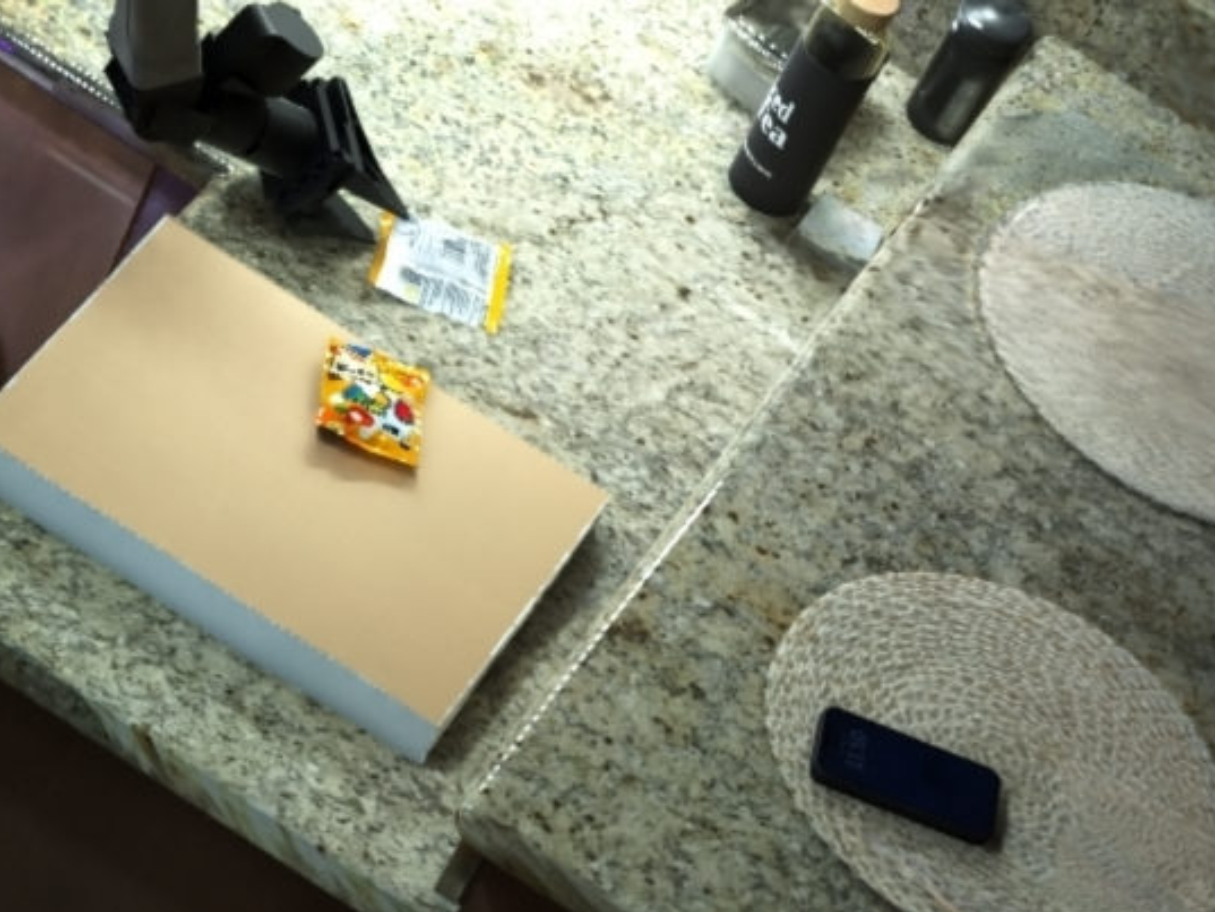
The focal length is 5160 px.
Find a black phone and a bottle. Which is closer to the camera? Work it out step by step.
Black phone: pixel (919, 770), depth ≈ 375.9 cm
Bottle: pixel (777, 175), depth ≈ 429.6 cm
Compare the depths: 375.9 < 429.6
Closer to the camera: black phone
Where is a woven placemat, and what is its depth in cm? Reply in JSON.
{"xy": [1159, 842], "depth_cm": 382.8}
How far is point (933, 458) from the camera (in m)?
4.023
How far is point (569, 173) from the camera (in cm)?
426.4
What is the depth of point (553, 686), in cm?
369.8
